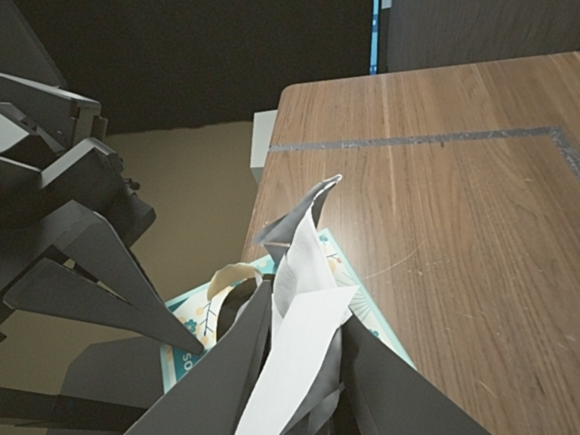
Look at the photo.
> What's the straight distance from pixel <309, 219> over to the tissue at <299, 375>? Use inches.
2 in
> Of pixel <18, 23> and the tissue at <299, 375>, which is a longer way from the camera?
Pixel <18, 23>
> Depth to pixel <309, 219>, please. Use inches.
4 in
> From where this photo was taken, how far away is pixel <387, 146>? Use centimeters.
51 cm
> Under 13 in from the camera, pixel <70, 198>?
Yes
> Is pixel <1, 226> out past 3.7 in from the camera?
Yes
